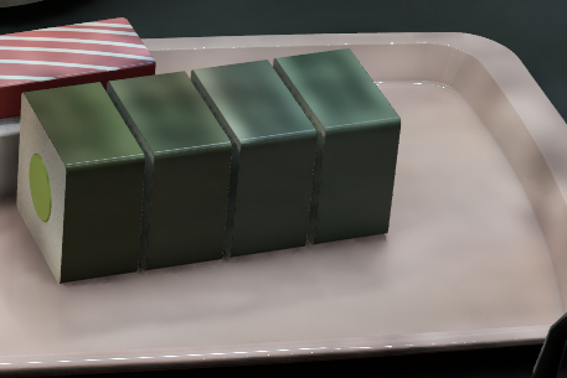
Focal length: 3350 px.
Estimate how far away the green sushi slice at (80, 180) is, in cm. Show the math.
Actual span ≈ 5.3 cm
Opposite edges: (76, 281), (85, 84)
Apparent span = √((85 − 76)² + (281 − 84)²) = 197 px
Depth = focal length × actual span / apparent span = 3350 × 5.3 / 197 = 90.1 cm
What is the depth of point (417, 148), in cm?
93.4
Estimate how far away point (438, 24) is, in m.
1.00
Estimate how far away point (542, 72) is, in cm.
97.6
